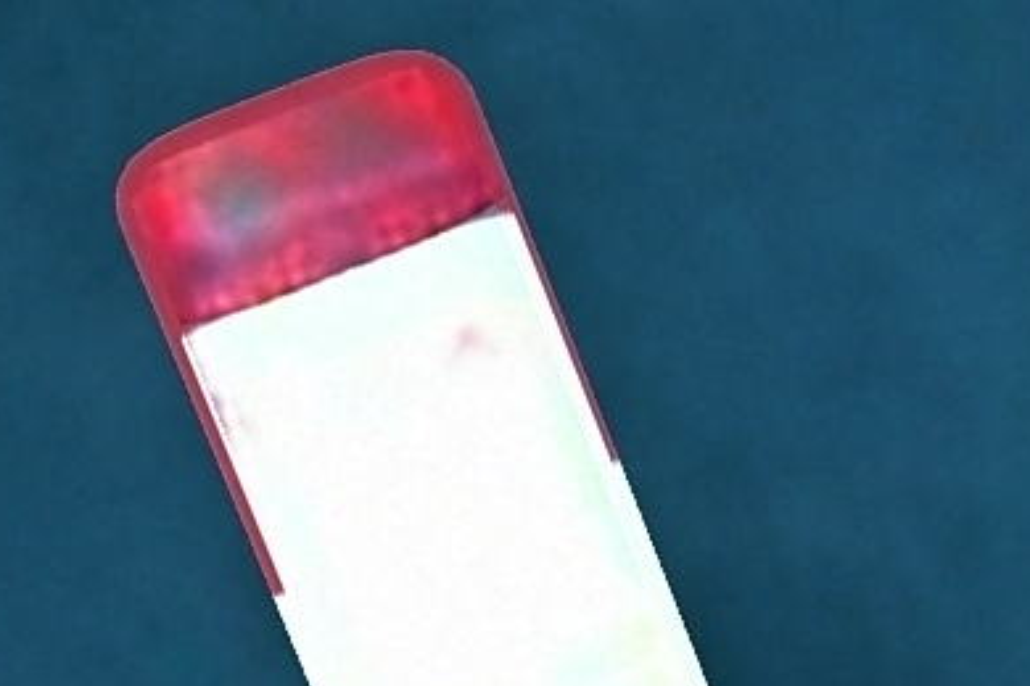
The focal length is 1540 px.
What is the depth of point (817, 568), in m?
0.283
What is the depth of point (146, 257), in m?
0.227
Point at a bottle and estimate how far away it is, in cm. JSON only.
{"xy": [405, 521], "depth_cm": 22.6}
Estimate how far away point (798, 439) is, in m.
0.281
